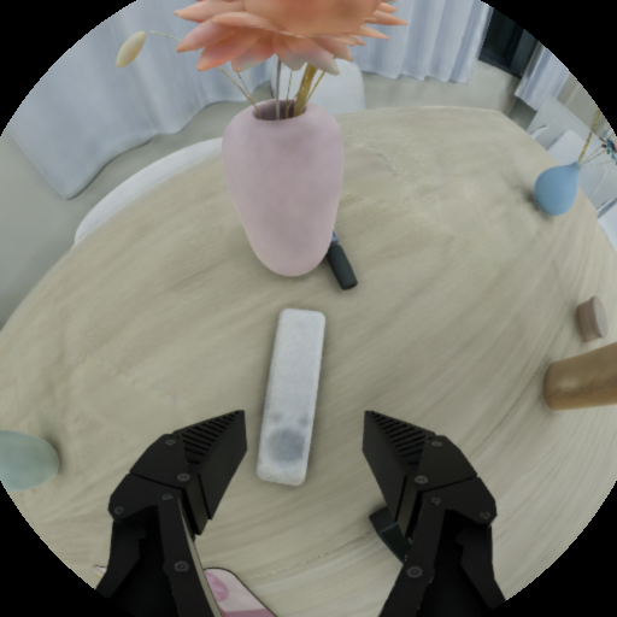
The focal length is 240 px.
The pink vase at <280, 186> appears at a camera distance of 11 cm.
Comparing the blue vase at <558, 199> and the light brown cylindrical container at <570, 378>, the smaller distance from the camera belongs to the light brown cylindrical container.
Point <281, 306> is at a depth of 22 cm.
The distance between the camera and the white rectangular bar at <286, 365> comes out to 19 cm.
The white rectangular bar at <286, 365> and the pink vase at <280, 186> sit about 13 cm from each other.
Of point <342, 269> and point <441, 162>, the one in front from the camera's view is point <342, 269>.
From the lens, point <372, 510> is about 15 cm away.
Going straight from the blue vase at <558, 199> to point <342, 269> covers 42 cm.
